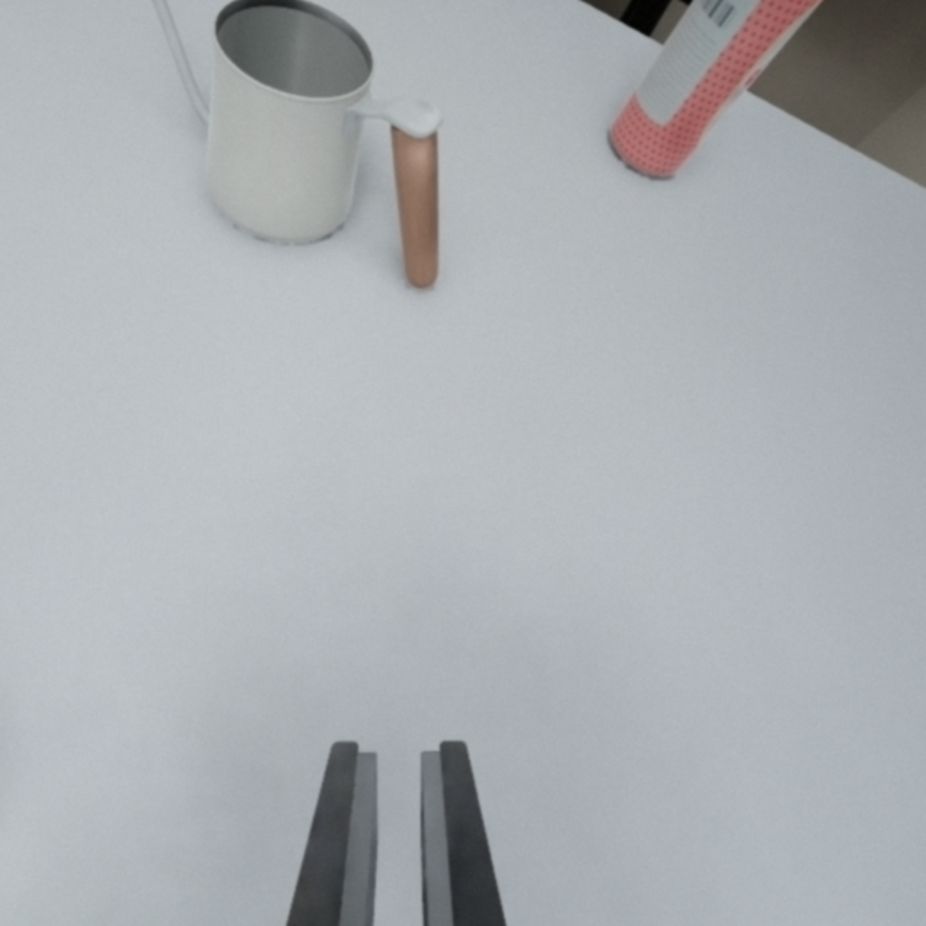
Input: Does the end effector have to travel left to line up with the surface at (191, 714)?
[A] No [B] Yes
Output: B
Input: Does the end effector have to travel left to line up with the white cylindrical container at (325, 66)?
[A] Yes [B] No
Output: A
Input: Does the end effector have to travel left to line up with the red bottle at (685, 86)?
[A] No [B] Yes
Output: A
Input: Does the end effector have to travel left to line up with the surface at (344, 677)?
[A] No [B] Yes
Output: B
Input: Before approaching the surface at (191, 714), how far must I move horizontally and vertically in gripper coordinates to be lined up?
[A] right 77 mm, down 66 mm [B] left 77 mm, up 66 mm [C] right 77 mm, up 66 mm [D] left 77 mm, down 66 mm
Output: D
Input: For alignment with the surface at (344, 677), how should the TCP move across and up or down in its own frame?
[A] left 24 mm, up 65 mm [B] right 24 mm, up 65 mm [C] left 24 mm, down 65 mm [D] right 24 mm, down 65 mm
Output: C
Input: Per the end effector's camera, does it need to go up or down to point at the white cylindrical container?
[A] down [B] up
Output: B
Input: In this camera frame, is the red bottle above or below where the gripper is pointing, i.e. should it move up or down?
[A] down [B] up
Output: B
